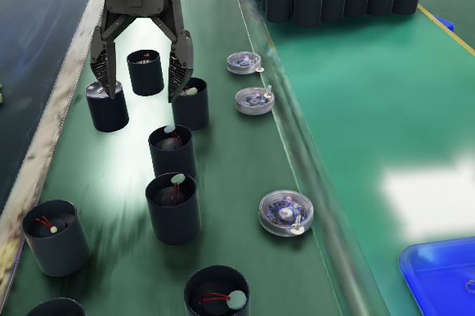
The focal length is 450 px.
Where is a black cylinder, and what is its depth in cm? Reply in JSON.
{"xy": [58, 242], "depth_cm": 50.0}
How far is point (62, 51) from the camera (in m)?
1.036
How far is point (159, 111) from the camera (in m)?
0.811
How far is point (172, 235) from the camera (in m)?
0.546
